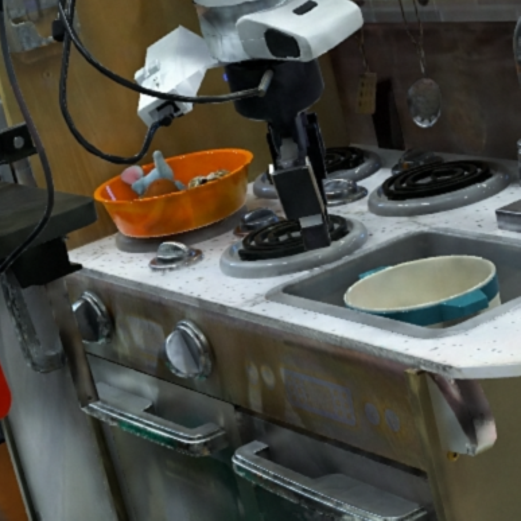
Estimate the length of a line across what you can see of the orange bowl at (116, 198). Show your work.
Real span ≈ 13.7 cm
Edges: (108, 212), (247, 177)
Span in the image = √((247 - 108)² + (212 - 177)²) = 143 px
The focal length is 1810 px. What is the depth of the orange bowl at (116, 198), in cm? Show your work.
Distance = focal length · real span / span in the image = 1810 · 13.7 / 143 = 173.4 cm
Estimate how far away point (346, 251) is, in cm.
156.5
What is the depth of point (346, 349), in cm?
137.0
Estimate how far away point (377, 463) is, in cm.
138.4
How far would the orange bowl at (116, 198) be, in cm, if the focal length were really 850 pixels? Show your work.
Distance = focal length · real span / span in the image = 850 · 13.7 / 143 = 81.4 cm
